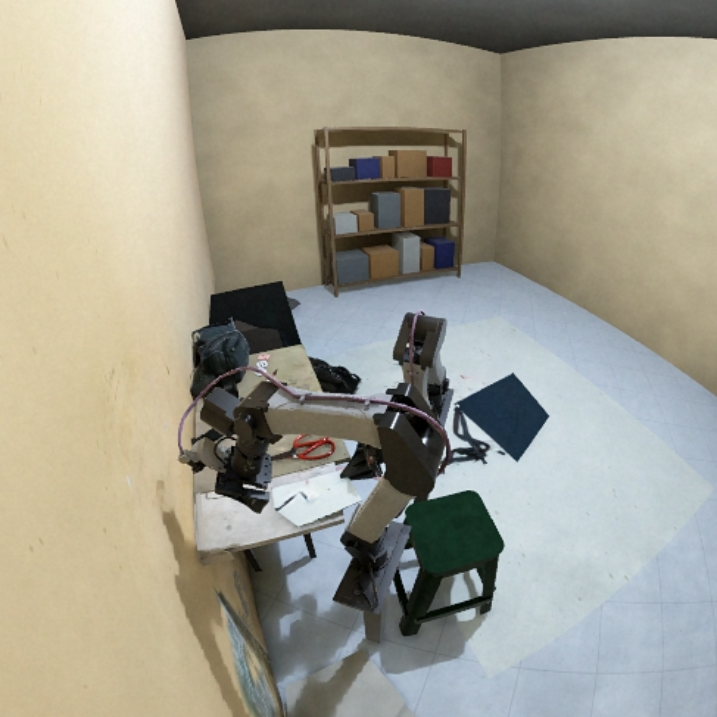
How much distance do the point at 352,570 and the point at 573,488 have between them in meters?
1.364

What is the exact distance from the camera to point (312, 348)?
2.723 meters

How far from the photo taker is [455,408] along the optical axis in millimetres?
2074

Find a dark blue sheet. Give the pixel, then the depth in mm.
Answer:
(514, 417), 1974 mm

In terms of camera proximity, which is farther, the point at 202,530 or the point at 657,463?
the point at 657,463

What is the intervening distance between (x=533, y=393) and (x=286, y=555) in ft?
5.631

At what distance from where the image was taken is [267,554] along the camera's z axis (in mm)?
1341

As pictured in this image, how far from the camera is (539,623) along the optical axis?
39.36 inches

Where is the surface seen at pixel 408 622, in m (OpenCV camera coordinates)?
(0.166, 0.867, 0.994)

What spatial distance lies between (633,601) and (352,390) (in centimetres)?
183.9

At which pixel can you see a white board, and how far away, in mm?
(315, 504), 821 mm

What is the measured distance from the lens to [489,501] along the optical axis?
1520mm

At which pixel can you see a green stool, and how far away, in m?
(458,536), 0.940 m

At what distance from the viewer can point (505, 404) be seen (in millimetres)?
2077

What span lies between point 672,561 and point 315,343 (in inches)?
104.26

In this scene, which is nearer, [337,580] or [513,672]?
[513,672]

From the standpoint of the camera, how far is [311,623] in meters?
1.088

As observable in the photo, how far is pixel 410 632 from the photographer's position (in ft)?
3.348

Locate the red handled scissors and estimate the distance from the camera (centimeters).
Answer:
(315, 445), 99.1 centimeters

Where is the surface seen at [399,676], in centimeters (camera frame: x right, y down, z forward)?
(14.0, 105.9, 90.5)

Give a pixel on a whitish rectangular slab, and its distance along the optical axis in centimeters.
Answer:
(233, 530), 76.6 centimeters

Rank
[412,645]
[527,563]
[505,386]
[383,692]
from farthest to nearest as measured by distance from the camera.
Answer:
[505,386], [527,563], [412,645], [383,692]
